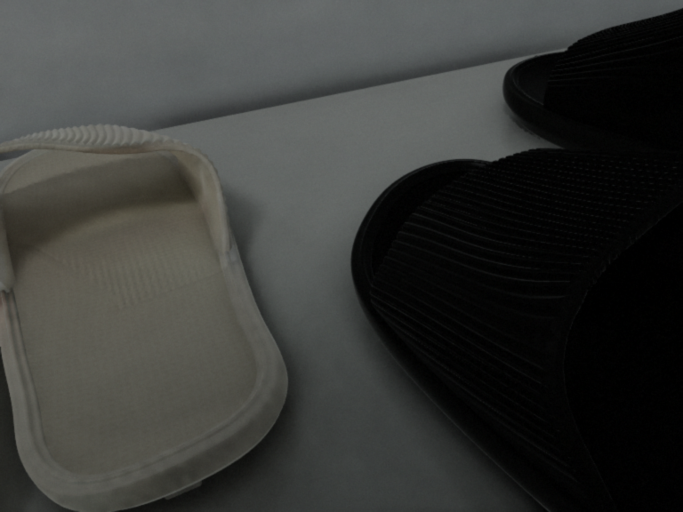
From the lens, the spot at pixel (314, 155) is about 355 millimetres away.
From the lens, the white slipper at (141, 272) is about 264 millimetres away.
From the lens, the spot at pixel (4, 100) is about 405 millimetres away.
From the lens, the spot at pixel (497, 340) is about 156 millimetres away.
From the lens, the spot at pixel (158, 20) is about 399 millimetres away.
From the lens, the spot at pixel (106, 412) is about 197 millimetres away.
